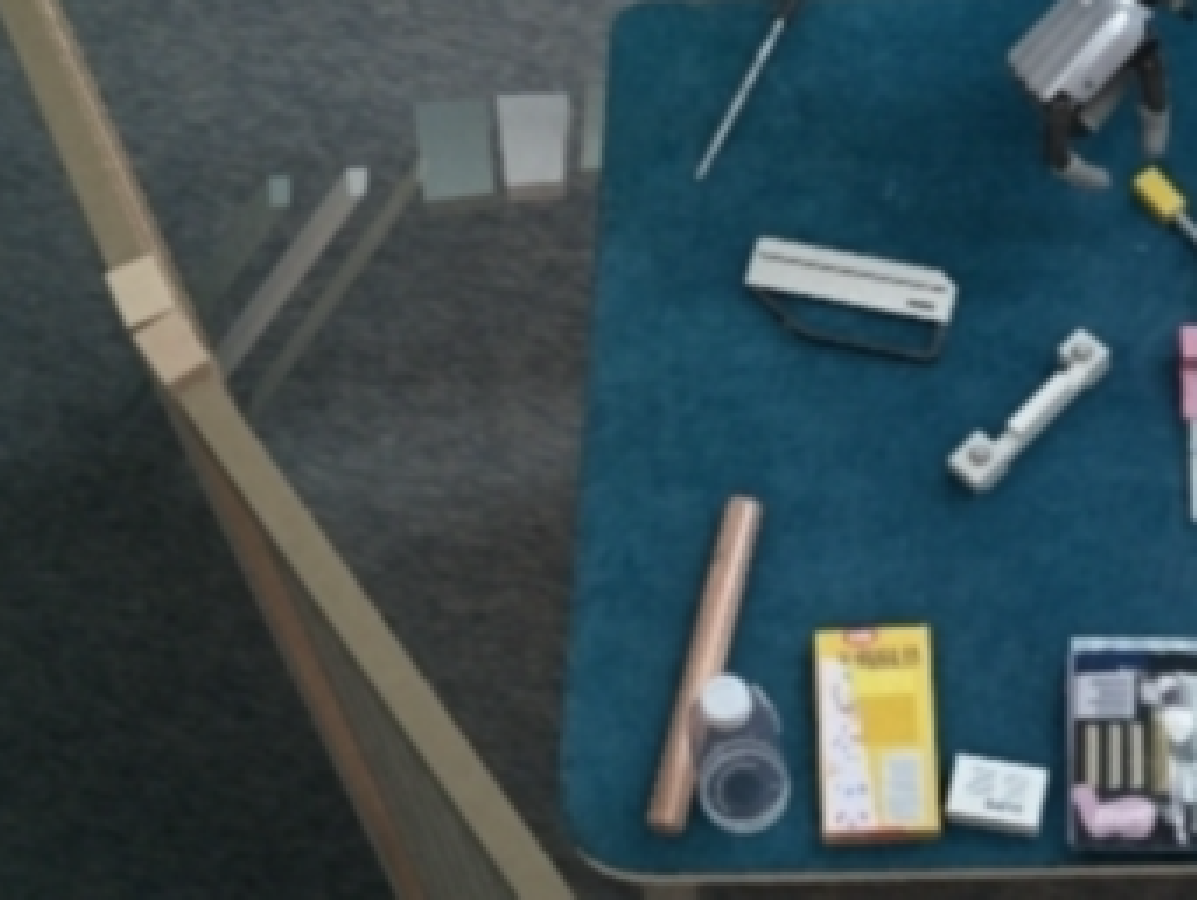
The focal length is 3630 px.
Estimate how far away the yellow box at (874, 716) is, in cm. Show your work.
Real size: about 15.2 cm
Edges: (870, 631), (882, 839)
Size in pixels = sqrt((882 - 870)^2 + (839 - 631)^2) = 208 px
Distance = focal length * real size / size in pixels = 3630 * 15.2 / 208 = 265.3 cm
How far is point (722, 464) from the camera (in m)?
2.66
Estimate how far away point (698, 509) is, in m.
2.64
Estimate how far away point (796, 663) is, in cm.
257.4
